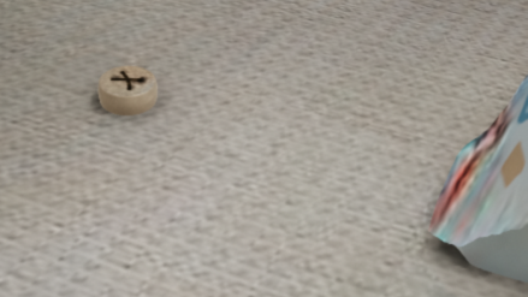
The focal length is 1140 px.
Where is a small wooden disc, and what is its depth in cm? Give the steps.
Position in the image: (141, 96)
Edge pixels: (97, 90), (157, 90)
Span in pixels = 157 − 97 = 60 px
Physical span ≈ 2.5 cm
Depth = focal length × physical span ÷ span in pixels = 1140 × 2.5 ÷ 60 = 47.5 cm
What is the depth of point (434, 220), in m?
0.416
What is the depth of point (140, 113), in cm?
48.3
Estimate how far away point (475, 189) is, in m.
0.417
